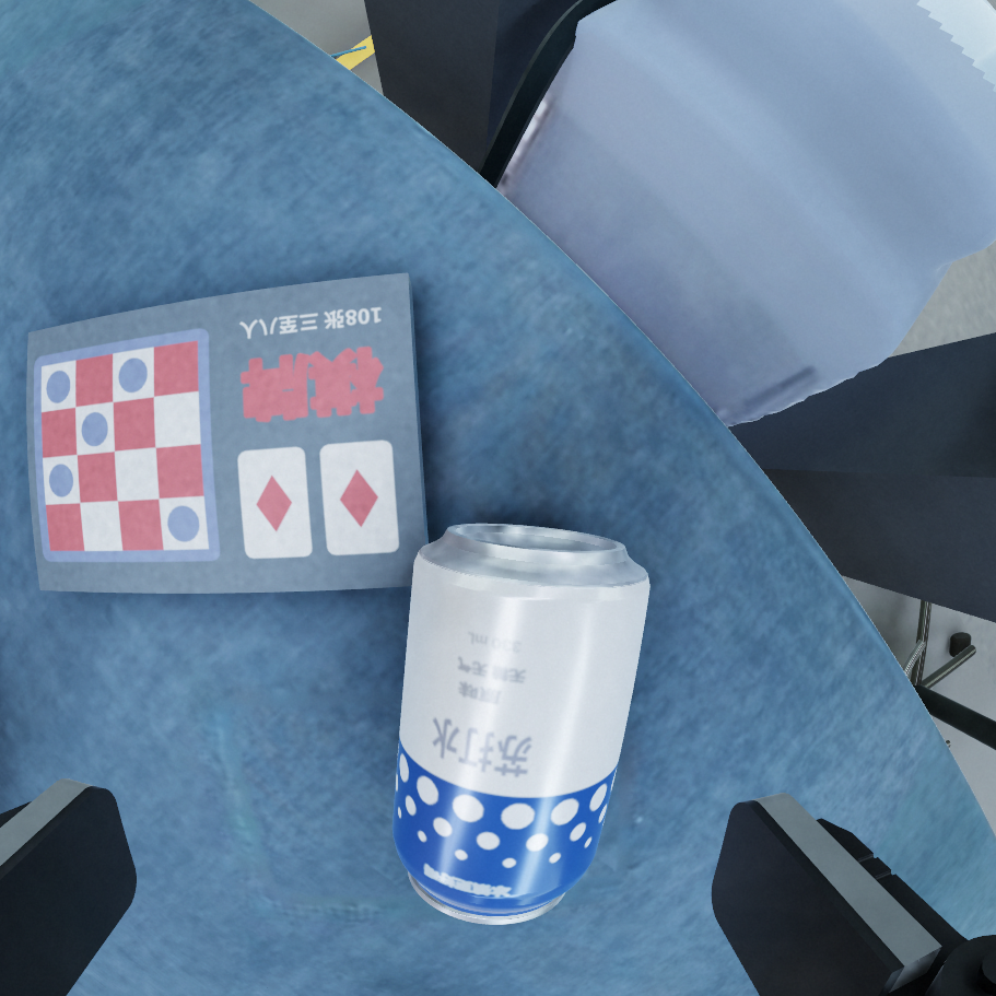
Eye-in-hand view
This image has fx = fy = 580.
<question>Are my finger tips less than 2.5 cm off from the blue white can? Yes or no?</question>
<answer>No</answer>
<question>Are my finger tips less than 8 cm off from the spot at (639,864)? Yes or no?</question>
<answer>No</answer>
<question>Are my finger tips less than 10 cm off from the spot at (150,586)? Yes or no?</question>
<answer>No</answer>
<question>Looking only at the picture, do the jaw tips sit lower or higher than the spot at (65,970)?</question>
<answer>Higher</answer>
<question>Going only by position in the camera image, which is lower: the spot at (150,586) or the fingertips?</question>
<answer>The fingertips</answer>
